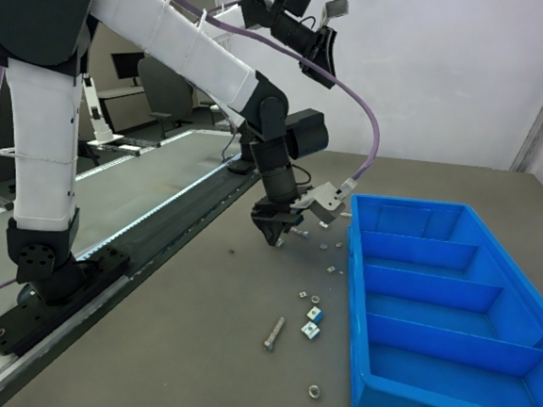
Prompt: Depth order question: does pixel <412, 112> come after pixel <322, 396> going away from the camera?
Response: Yes

Prompt: Could you estimate how far pixel <485, 59> is from the camera? I need it in centimetres. Digits only.
Response: 71.9

Prompt: distance from camera to pixel <542, 370>? I need it in centimetres. Digits only.
Response: 27.7

Prompt: What's the depth of pixel <515, 355> in this frame? I need it in centimetres. Digits only.
Response: 28.4

Prompt: Find the depth of pixel <541, 388>. I need it in centimetres. Digits only.
Response: 27.6

Prompt: Camera-to-pixel <133, 374> range? I need it in centimetres. Digits only.
Response: 30.2

